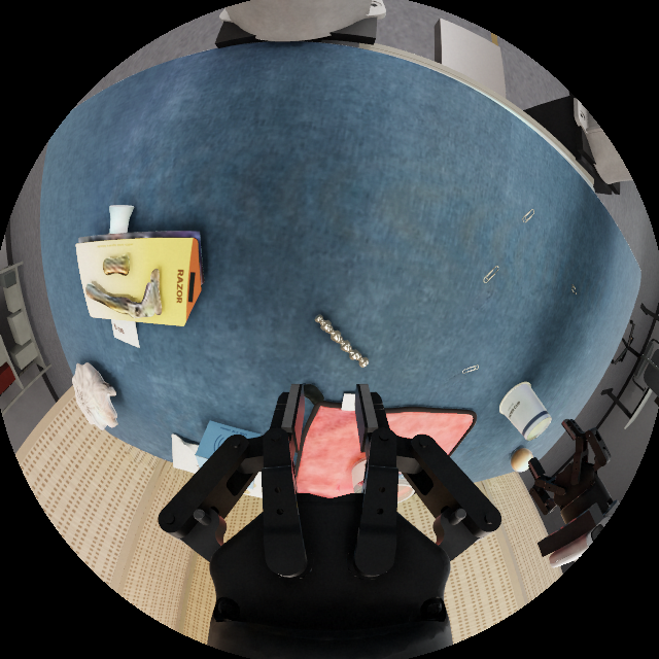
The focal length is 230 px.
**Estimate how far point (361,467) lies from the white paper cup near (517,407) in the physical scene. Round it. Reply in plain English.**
The 3D distance between the white paper cup near (517,407) and point (361,467) comes to 11 inches.

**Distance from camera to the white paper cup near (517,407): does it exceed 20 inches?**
No.

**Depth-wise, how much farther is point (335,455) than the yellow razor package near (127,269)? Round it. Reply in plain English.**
Subtracting the depth of the yellow razor package near (127,269) from that of point (335,455) gives 7 inches.

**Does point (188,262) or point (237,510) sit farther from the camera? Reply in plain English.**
Of point (188,262) and point (237,510), the one with the larger depth is point (237,510).

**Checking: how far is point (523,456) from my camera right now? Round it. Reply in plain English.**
Relative to the camera, point (523,456) sits at a depth of 15 inches.

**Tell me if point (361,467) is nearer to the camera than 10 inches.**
No.

